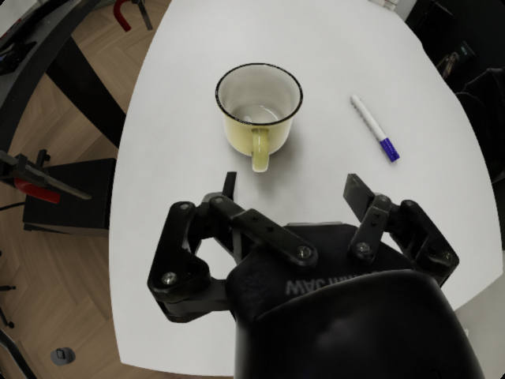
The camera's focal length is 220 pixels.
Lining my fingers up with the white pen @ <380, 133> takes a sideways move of 17.2 centimetres to the right.
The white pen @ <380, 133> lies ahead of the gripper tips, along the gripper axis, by 14.1 centimetres.
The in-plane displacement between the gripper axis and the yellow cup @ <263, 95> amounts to 1.6 centimetres to the left and 5.2 centimetres up.
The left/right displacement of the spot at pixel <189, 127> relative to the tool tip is 12.5 centimetres to the left.
